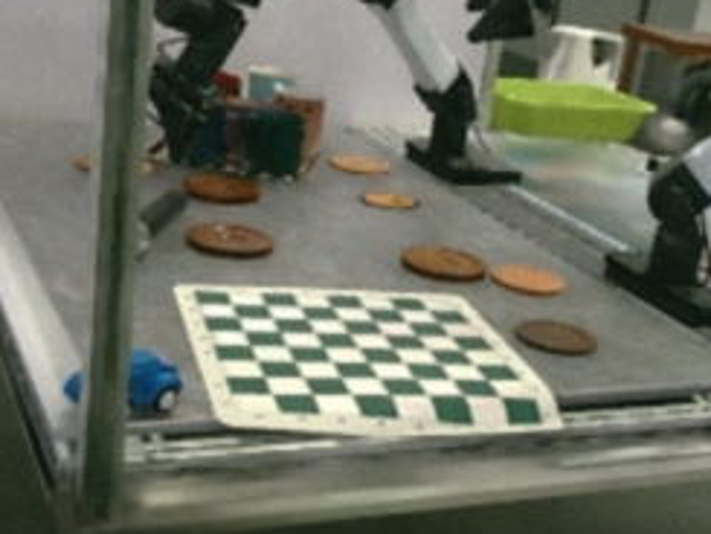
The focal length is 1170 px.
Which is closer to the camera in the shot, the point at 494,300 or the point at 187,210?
the point at 494,300

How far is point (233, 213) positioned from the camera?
1585mm

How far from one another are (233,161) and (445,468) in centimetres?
90.7

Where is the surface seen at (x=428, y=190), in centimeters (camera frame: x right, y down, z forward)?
(11.4, -12.0, 185.1)

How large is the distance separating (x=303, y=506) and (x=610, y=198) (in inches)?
44.57

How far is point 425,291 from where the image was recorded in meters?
1.381

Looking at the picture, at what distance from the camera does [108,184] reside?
0.806m

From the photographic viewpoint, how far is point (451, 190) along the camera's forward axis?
6.141 feet

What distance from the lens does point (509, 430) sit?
1.076 meters

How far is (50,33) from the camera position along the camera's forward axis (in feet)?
6.465

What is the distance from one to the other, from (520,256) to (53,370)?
0.723m

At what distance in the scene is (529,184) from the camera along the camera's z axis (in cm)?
196.9

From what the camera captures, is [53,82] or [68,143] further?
[53,82]

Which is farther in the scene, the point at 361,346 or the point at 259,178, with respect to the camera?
the point at 259,178

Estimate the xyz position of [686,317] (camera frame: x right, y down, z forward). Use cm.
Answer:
(39.2, 6.0, 138.5)

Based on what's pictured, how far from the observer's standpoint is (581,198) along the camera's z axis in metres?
1.919

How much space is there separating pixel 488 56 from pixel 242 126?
2.235ft

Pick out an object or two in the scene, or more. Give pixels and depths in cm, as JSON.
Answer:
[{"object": "dark green cup", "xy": [282, 132], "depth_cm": 174.5}, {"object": "brown wooden coaster", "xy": [465, 262], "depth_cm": 148.0}]
